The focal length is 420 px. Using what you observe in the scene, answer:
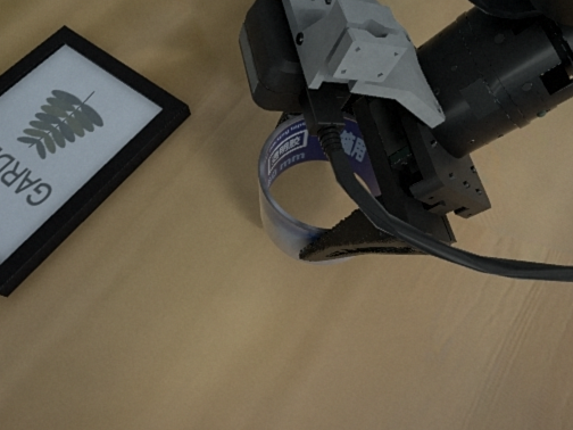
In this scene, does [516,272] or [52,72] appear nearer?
[516,272]

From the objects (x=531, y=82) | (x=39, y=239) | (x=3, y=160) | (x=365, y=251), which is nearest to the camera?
(x=531, y=82)

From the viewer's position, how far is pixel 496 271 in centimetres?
14.6

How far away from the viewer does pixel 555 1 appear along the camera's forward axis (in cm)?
12.9

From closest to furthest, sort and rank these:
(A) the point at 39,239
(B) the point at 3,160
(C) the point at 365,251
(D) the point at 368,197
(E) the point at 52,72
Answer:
(D) the point at 368,197 → (C) the point at 365,251 → (A) the point at 39,239 → (B) the point at 3,160 → (E) the point at 52,72

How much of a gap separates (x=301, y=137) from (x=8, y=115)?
262 mm

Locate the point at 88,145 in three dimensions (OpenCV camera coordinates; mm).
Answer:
(-163, -57, 354)

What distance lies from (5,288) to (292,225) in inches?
8.70

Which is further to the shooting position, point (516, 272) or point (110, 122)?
point (110, 122)

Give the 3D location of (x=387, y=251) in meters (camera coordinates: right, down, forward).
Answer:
(0.056, 0.020, 0.234)

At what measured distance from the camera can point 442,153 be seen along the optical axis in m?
0.191

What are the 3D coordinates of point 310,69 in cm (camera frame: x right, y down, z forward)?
(0.9, -4.9, 14.6)

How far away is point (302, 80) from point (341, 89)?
18 mm

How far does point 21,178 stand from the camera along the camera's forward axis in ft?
1.118

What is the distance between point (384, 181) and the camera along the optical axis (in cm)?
18.6

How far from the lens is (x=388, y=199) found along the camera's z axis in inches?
7.23

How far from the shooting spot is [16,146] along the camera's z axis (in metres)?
0.353

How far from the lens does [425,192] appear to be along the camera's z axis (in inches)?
6.96

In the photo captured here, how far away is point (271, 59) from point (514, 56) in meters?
0.095

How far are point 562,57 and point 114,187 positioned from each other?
1.004ft

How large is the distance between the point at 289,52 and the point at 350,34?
0.038 metres

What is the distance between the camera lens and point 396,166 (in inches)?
7.33

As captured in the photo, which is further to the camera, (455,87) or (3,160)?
(3,160)
